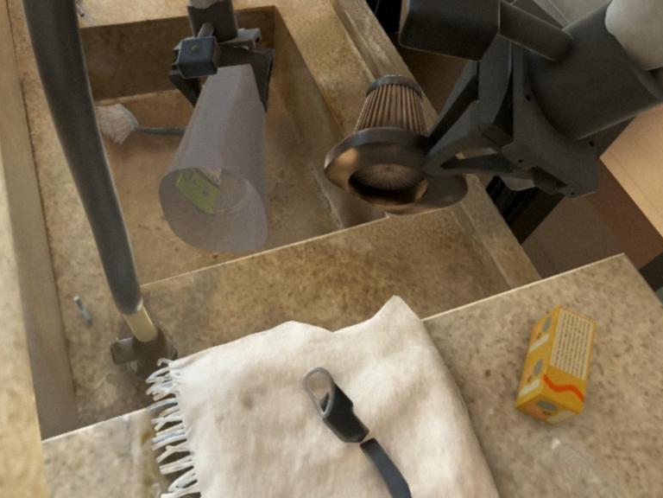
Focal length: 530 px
Which one's nearer, the dark grey tap at pixel (82, 139) or the grey tapered container at pixel (219, 143)?
the dark grey tap

Compared with pixel (350, 447), is the grey tap handle at pixel (121, 357) closer to the camera? (yes/no)
no

Who is nearer to the camera, pixel (579, 156) or the brown pleated cone filter at pixel (382, 157)?
pixel (579, 156)

Depth ordering question: the white towel at pixel (429, 443) in front of the grey dish brush at pixel (123, 122) relative to the camera? (yes/no)
yes

